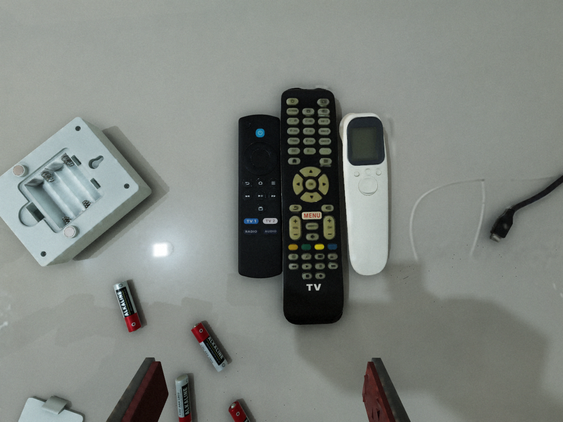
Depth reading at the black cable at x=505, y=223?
225 millimeters from the camera.
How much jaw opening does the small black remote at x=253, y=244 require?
Just about 37 millimeters.
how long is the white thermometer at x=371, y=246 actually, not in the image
It's 135 millimeters long.
